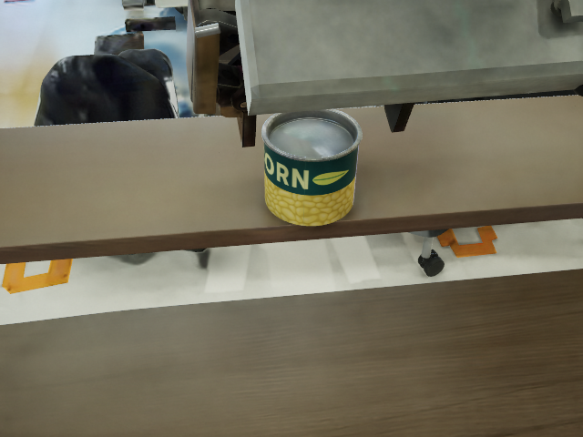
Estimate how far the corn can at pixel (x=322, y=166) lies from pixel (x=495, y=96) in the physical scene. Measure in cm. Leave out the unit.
95.2
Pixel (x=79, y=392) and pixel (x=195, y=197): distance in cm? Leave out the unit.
17.5
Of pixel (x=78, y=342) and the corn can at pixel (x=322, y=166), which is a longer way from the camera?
pixel (x=78, y=342)
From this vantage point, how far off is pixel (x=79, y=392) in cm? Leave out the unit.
48.4
